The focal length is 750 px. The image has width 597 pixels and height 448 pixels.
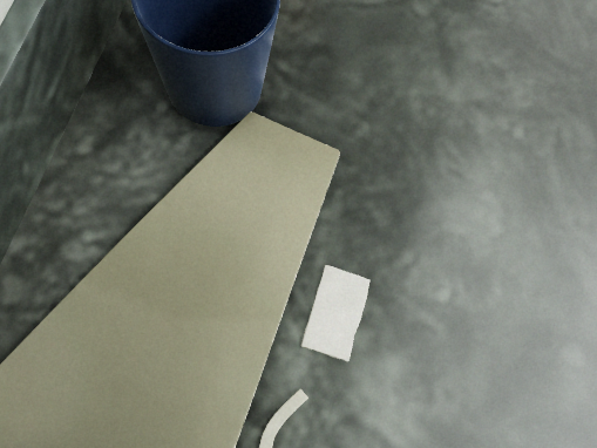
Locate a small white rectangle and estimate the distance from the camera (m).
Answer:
[344, 296], 0.500 m

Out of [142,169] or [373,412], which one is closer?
[373,412]

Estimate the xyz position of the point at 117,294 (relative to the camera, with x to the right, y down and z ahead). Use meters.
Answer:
(-0.117, 0.046, 0.490)

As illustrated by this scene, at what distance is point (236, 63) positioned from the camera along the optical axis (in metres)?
0.453

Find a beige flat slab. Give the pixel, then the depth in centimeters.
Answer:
(224, 251), 50.2 centimeters

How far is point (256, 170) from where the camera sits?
0.523m

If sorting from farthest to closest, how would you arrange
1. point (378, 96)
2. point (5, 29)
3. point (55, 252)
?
point (378, 96) → point (55, 252) → point (5, 29)

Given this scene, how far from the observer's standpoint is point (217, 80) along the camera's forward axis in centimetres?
46.8

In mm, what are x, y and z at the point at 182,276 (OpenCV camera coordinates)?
(-76, 34, 495)

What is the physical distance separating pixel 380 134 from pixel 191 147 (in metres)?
0.136

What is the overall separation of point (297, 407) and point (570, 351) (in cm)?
18.4

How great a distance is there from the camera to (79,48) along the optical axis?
20.43 inches

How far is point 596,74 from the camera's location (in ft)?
1.867

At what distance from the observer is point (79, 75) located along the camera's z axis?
53.2 cm

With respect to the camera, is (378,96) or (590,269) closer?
(590,269)

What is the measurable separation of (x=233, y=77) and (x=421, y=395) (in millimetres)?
234

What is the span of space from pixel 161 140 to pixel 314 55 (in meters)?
0.132

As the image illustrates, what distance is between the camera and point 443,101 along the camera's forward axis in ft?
1.828

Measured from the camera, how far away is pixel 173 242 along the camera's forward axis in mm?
503
